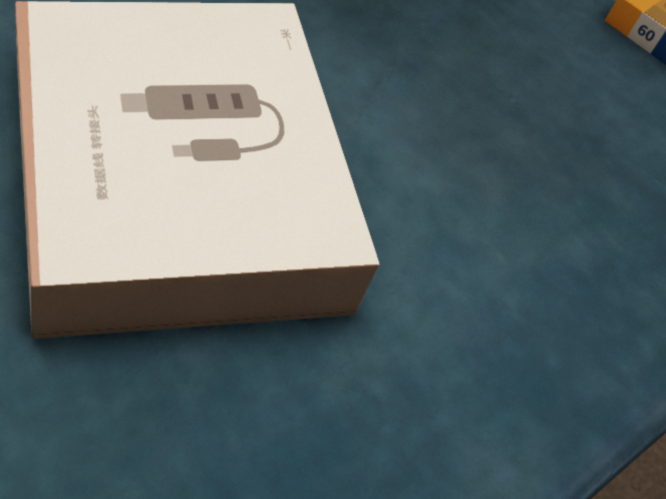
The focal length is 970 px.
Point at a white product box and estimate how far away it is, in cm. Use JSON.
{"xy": [242, 165], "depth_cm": 51.5}
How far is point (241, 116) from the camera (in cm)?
53.6
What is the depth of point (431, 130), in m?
0.63
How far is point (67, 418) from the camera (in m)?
0.47
